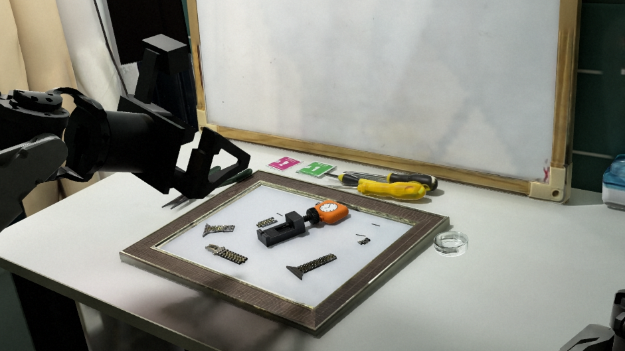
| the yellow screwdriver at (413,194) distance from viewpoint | 99.7 cm. |
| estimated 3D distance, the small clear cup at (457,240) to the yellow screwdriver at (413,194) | 11.6 cm. |
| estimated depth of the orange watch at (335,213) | 96.4 cm. |
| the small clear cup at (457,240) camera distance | 90.0 cm. |
